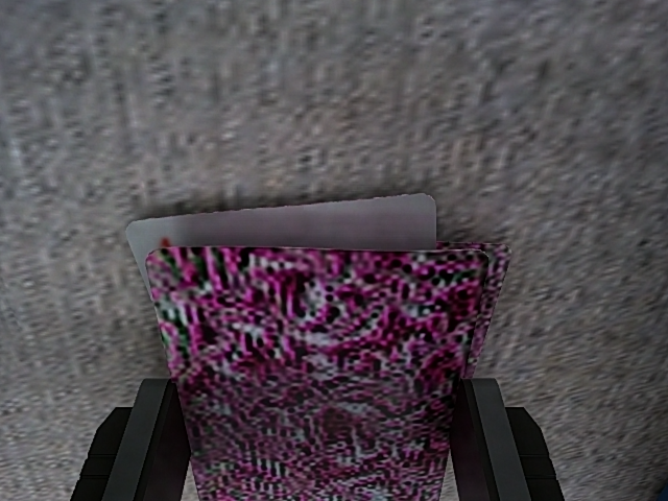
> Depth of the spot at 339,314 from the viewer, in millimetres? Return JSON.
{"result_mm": 104}
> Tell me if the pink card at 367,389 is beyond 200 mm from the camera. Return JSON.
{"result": false}
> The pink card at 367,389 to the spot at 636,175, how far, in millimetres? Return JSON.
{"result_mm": 64}
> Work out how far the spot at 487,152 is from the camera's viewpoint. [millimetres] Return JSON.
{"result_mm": 105}
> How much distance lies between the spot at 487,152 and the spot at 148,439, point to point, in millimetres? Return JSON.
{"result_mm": 78}
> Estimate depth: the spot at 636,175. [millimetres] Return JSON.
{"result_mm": 107}
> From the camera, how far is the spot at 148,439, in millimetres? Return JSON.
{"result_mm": 103}
